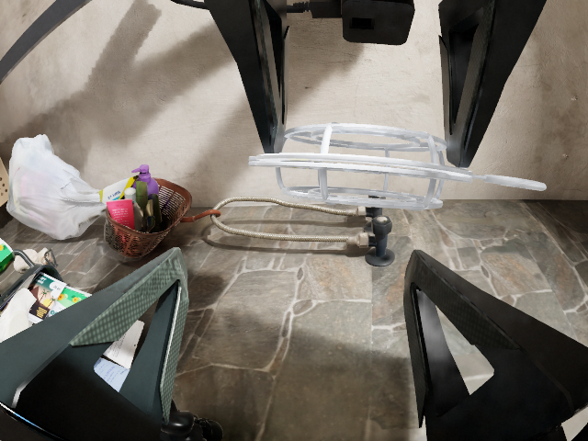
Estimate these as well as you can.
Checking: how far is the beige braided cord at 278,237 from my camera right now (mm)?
467 millimeters.
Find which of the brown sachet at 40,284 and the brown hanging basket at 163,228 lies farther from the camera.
The brown hanging basket.
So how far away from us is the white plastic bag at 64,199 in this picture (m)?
0.510 meters.
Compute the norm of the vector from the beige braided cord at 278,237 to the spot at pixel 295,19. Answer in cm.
39.9 centimeters.
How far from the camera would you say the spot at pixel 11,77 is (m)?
0.573 meters.
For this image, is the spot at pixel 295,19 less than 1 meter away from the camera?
Yes.
